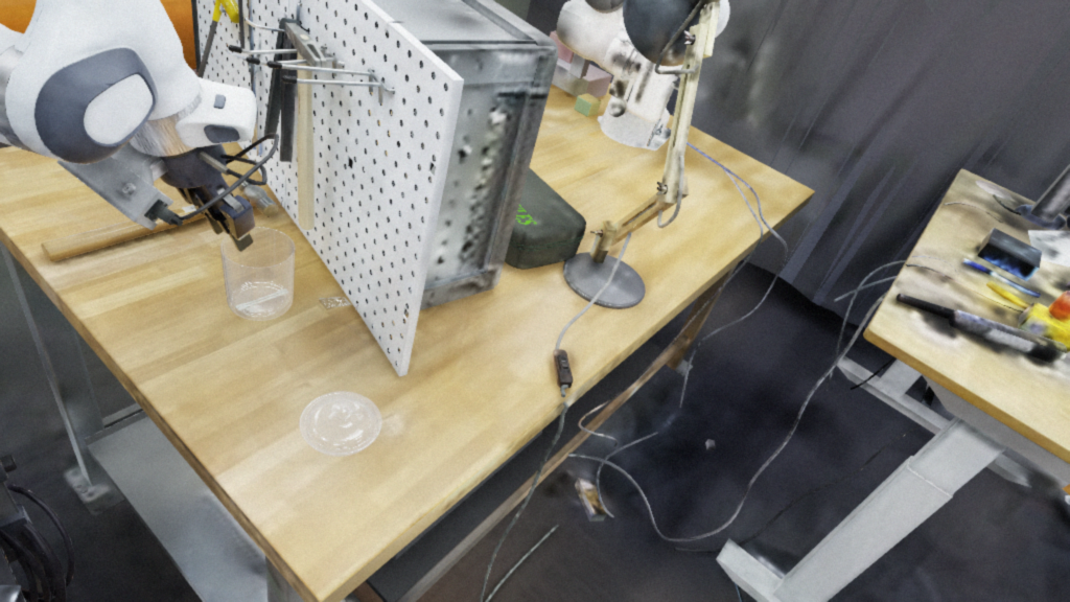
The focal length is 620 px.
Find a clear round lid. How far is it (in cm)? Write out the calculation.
Location: (320, 427)
Edges: (298, 423), (382, 423)
Size in the image = 382 − 298 = 84 px
Physical size ≈ 9.4 cm
Depth = focal length × physical size / size in the image = 620 × 9.4 / 84 = 69.4 cm
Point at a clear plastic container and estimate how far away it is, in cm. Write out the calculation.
Location: (265, 262)
Edges: (257, 227), (257, 320)
Size in the image = 320 − 227 = 93 px
Physical size ≈ 12.6 cm
Depth = focal length × physical size / size in the image = 620 × 12.6 / 93 = 84.0 cm
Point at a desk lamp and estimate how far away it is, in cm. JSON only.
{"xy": [684, 27], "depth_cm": 89.9}
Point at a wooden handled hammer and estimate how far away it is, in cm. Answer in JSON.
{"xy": [303, 125], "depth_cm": 79.1}
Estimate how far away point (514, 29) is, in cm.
77.4
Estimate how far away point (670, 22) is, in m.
0.911
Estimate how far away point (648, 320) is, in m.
1.050
